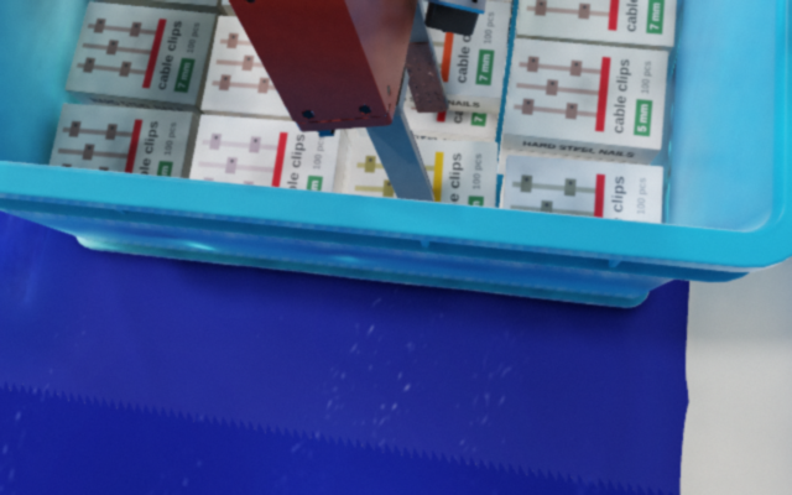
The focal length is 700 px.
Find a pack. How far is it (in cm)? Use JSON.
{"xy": [629, 93], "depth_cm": 42.6}
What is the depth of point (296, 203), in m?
0.275
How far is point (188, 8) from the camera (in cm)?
47.6
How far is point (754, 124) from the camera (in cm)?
29.0
